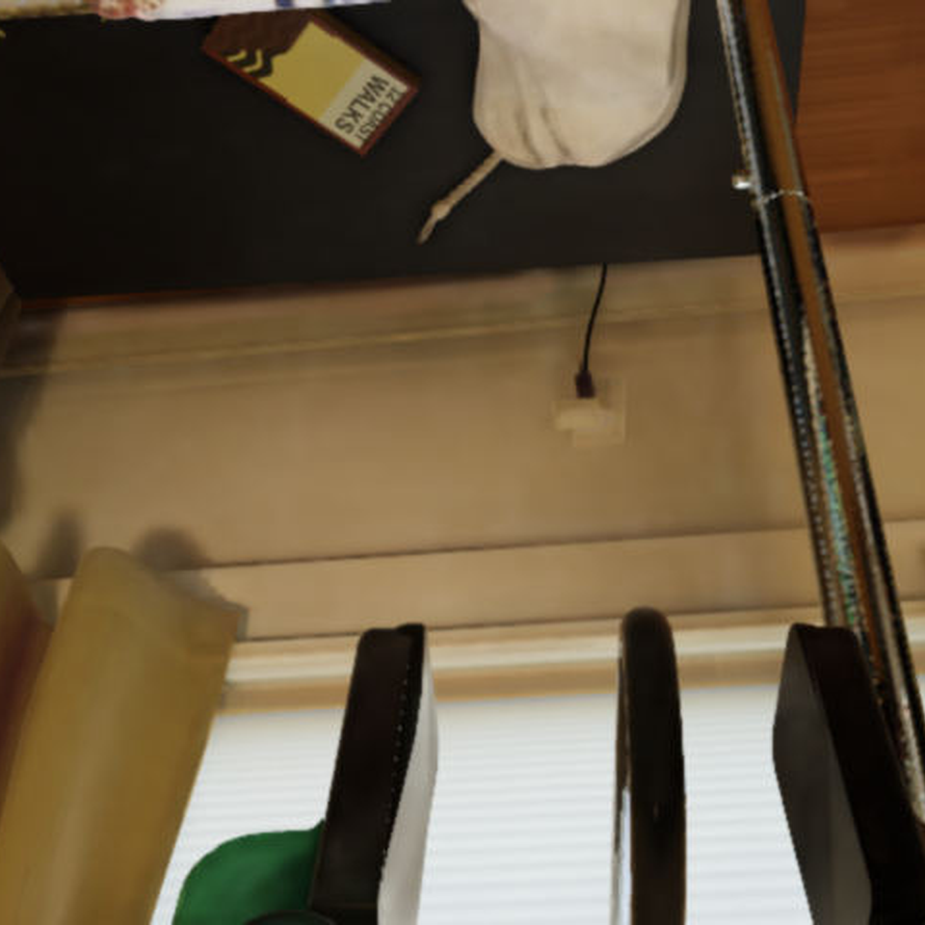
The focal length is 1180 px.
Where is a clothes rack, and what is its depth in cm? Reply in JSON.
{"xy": [839, 544], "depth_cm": 38.4}
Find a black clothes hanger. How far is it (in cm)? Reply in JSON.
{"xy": [642, 752], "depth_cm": 13.7}
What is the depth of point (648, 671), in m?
0.142
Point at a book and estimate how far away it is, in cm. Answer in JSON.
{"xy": [351, 110], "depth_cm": 118.3}
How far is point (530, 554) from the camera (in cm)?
148.2
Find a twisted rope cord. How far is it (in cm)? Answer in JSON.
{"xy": [451, 197], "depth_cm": 127.6}
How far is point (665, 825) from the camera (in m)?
0.134
